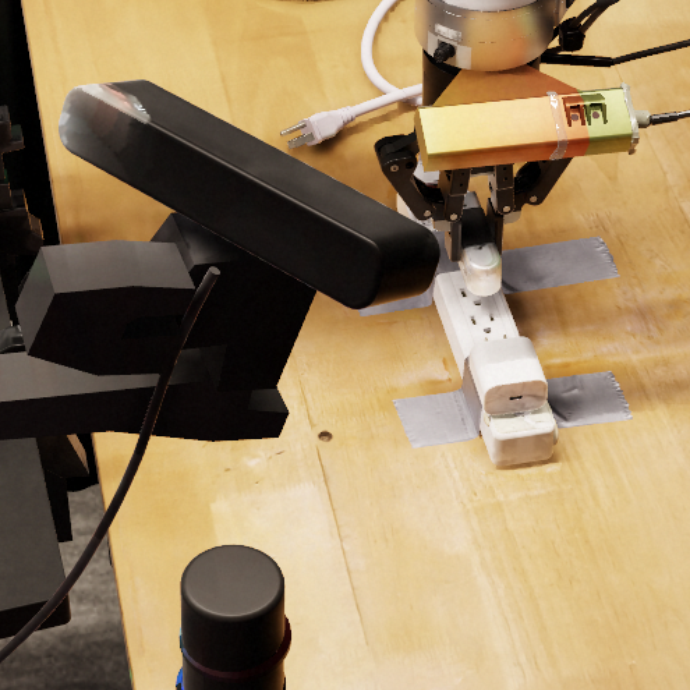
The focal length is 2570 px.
Depth to the white charger plug adapter at (x=515, y=379), please. Report lengths in metres. Answer in JSON.

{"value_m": 1.65}

Which sits further from the lens, the white power cord at (x=322, y=127) or the spot at (x=488, y=598)? Answer in JSON.

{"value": "white power cord at (x=322, y=127)"}

what depth is the spot at (x=662, y=403) at
Report lengths in metres. Answer in JSON.

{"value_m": 1.72}

Is the spot at (x=350, y=586) nearer to the camera than the spot at (x=227, y=434), or the other way round? Answer in JSON.

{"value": "spot at (x=227, y=434)"}

Let me know the depth of the spot at (x=410, y=112). Report lengths in metres. Answer in JSON.

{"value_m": 1.95}

